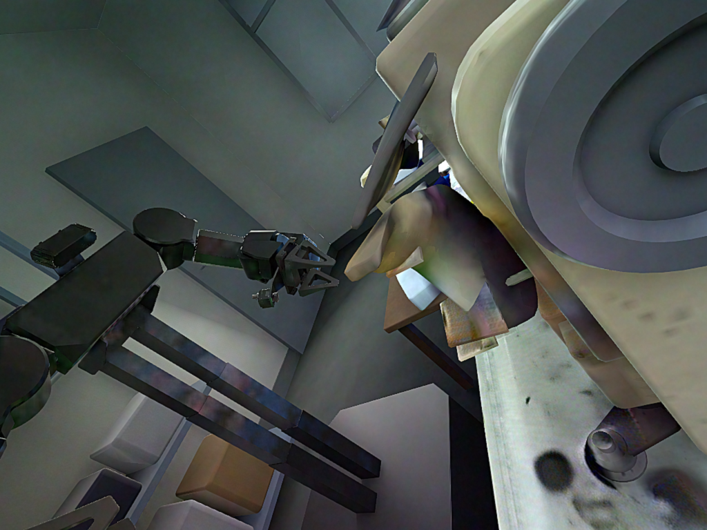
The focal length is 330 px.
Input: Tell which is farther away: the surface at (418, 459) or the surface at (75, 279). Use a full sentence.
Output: Comparing the surface at (418, 459) with the surface at (75, 279), the object at greater depth is the surface at (418, 459).
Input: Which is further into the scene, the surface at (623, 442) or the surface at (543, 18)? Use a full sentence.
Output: Comparing the surface at (543, 18) and the surface at (623, 442), the more distant object is the surface at (623, 442).
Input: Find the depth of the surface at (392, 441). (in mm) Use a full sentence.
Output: From the lens, the surface at (392, 441) is about 1097mm away.
